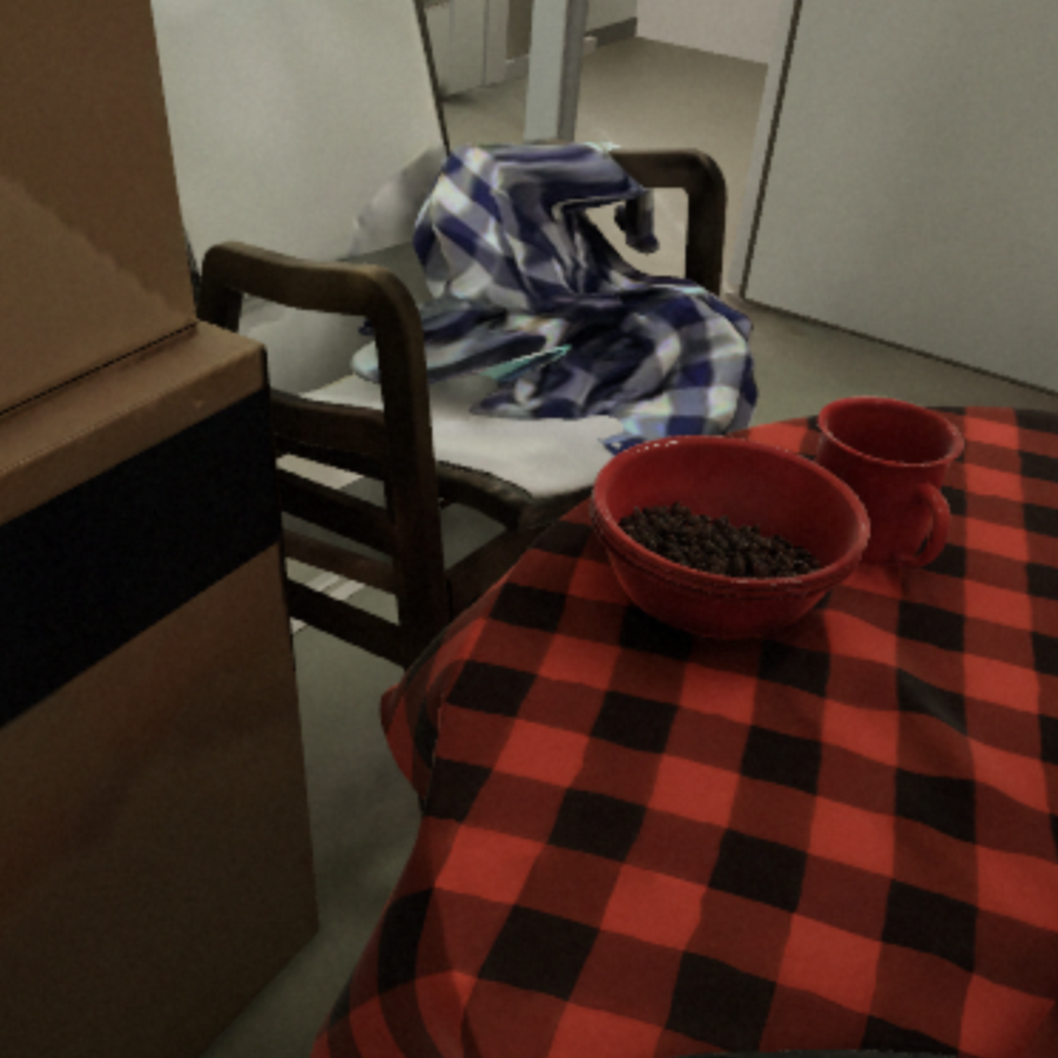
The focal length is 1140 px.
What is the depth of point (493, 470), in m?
1.093
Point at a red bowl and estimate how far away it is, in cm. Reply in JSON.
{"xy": [783, 479], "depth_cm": 73.0}
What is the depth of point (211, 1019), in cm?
125.4
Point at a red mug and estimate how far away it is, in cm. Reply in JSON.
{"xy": [897, 482], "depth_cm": 71.1}
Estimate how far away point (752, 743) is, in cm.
61.6
